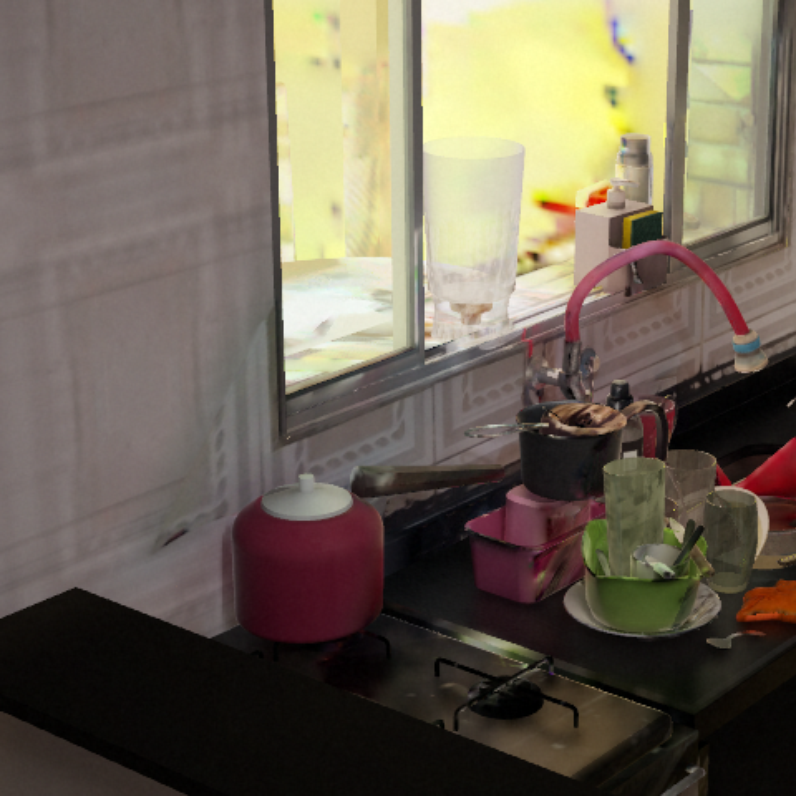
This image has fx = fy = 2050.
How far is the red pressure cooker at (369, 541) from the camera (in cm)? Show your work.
Actual size ≈ 18.4 cm
Opposite edges: (366, 466), (373, 619)
Size in the image = √((373 − 366)² + (619 − 466)²) = 153 px
Depth = focal length × actual size / size in the image = 2050 × 18.4 / 153 = 246.5 cm
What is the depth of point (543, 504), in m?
2.640
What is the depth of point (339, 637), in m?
2.406
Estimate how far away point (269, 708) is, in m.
2.035
